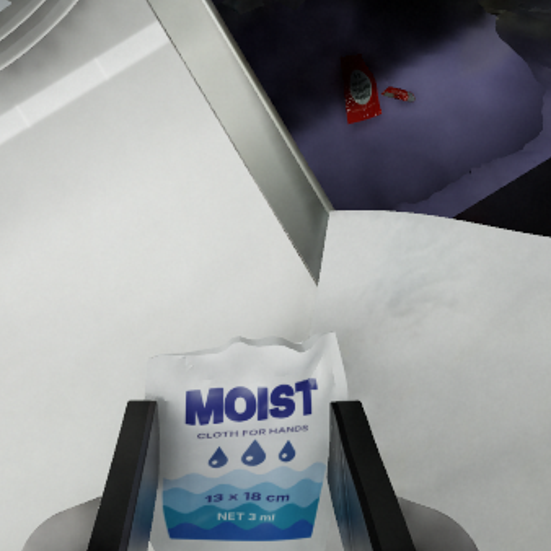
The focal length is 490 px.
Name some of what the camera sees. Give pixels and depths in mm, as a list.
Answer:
- torn red sauce packet [365, 108]: 514 mm
- hand wipe packet [229, 458]: 125 mm

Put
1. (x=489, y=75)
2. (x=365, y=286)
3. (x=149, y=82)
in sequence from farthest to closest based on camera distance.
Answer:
(x=489, y=75)
(x=365, y=286)
(x=149, y=82)

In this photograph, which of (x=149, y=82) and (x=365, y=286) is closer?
(x=149, y=82)

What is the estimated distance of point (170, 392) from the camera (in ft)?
0.395

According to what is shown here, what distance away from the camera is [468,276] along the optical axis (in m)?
0.180

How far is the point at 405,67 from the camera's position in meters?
0.513

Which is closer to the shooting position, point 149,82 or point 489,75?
point 149,82

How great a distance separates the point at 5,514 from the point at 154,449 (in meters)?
0.107

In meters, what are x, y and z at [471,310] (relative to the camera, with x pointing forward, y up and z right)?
(0.184, -0.008, 0.066)

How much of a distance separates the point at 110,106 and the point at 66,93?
0.015 m

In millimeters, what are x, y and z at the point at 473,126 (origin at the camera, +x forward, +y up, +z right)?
(538, 171, 212)

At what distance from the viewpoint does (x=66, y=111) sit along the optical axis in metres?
0.152

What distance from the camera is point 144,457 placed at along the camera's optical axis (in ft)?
0.343

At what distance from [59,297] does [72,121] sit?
0.199ft

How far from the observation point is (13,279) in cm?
16.4

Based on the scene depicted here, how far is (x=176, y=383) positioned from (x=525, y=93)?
0.557 m

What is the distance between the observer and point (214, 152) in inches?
6.38

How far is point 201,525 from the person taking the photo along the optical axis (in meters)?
0.129
